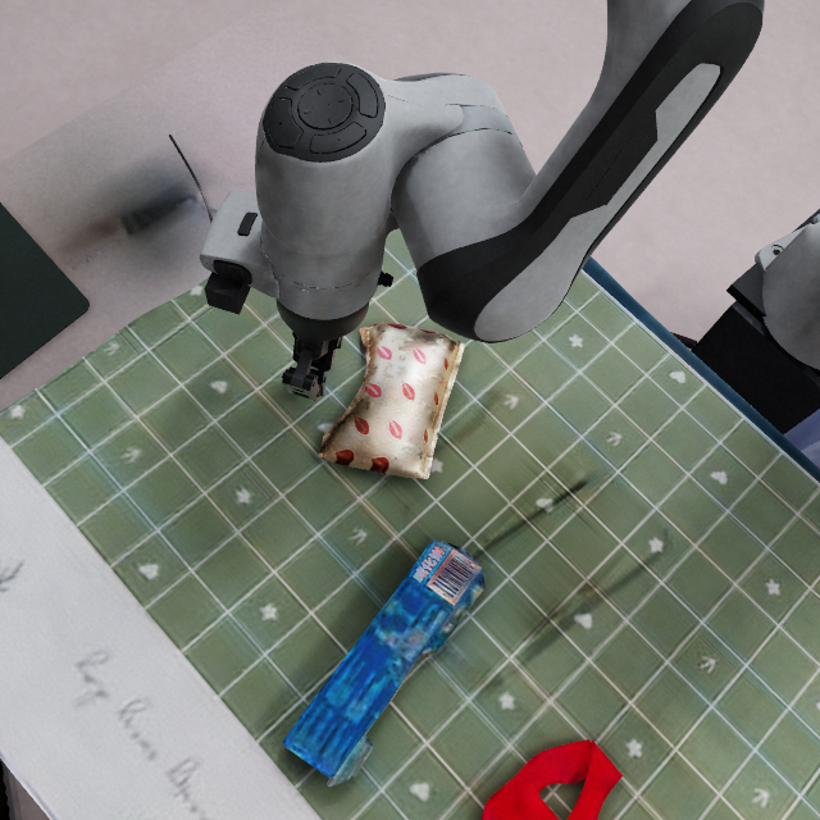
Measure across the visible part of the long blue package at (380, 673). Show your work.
Physical size ≈ 20.9 cm
Endpoints: (313, 765), (468, 554)
Size in the image = √((468 − 313)² + (765 − 554)²) = 262 px
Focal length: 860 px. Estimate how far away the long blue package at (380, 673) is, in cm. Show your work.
Distance from the camera = focal length × physical size ÷ size in the image = 860 × 20.9 ÷ 262 = 68.6 cm
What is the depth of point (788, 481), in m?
0.835
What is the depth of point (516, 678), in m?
0.736
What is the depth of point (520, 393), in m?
0.843
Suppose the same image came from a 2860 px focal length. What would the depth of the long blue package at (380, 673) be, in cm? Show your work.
Distance from the camera = focal length × physical size ÷ size in the image = 2860 × 20.9 ÷ 262 = 228.1 cm
